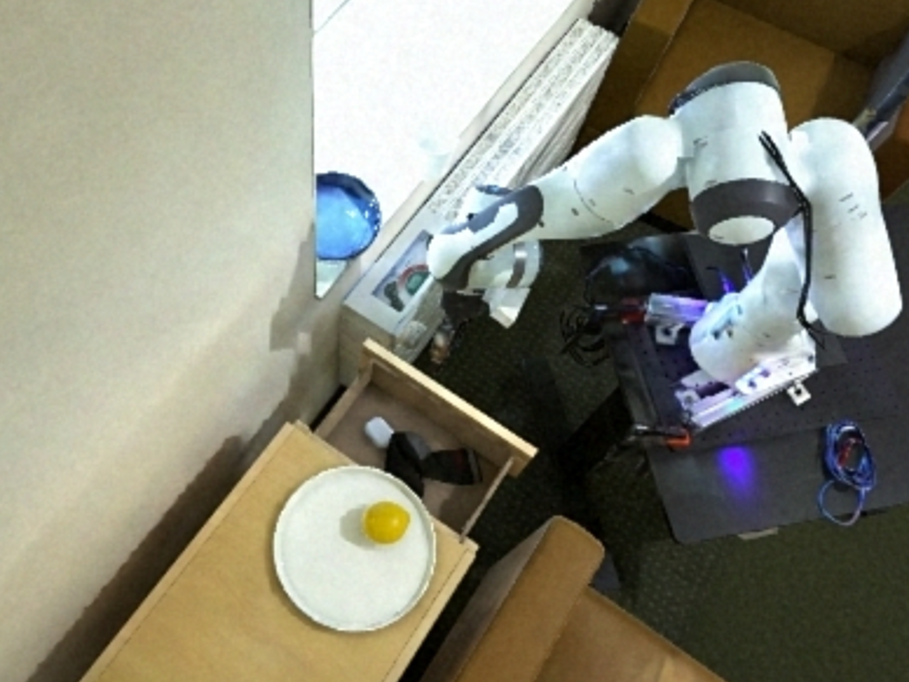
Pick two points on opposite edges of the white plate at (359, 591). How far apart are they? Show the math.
Real size ~ 26.2 cm
Edges: (354, 466), (354, 630)
Size in the image = 630 - 466 = 164 px
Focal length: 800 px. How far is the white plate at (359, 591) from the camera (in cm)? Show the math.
Depth = focal length * real size / size in the image = 800 * 26.2 / 164 = 127.8 cm
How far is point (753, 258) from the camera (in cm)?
152.5
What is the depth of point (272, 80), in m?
0.898
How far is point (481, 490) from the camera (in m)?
1.550
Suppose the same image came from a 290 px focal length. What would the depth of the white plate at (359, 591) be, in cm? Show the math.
Depth = focal length * real size / size in the image = 290 * 26.2 / 164 = 46.3 cm
